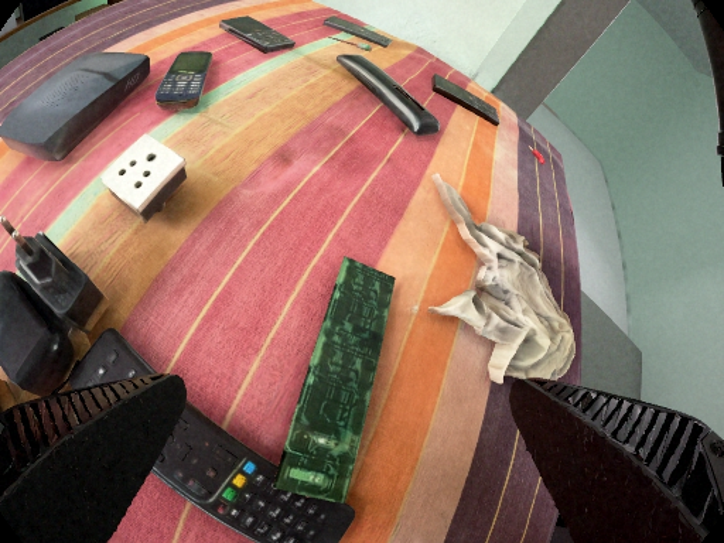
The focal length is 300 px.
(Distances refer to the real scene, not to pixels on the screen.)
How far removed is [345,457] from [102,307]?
0.166m

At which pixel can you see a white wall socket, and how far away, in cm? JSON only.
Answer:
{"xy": [129, 173], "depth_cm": 14.6}

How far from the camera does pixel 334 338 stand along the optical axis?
0.175 m

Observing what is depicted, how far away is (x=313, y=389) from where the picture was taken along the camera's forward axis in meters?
0.156

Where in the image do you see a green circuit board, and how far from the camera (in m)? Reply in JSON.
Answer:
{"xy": [306, 460], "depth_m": 0.135}

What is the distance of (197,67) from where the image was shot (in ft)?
0.766

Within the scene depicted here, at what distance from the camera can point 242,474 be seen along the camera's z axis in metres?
0.121

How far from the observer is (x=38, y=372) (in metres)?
0.080

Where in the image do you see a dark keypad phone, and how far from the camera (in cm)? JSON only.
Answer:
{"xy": [190, 74], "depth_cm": 22.5}

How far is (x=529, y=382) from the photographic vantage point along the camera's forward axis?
0.065 metres

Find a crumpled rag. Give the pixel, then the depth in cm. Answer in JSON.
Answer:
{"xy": [516, 308], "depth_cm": 22.5}

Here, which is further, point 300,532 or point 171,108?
point 171,108

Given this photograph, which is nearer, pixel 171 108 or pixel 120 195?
pixel 120 195

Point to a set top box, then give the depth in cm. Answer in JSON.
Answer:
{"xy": [77, 112], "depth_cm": 14.4}

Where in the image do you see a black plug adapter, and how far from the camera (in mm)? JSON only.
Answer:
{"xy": [72, 304], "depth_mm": 103}

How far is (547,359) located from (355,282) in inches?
6.96

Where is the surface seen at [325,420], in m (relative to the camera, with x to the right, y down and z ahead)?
(-0.020, 0.082, 0.149)

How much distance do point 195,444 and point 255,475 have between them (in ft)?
0.114

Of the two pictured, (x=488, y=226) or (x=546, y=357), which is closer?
(x=546, y=357)

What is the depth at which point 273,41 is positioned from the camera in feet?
0.992

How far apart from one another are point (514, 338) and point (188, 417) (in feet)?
0.741

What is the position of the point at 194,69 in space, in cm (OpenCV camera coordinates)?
(-17.6, -21.2, 23.0)

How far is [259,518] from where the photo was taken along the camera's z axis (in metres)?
0.112
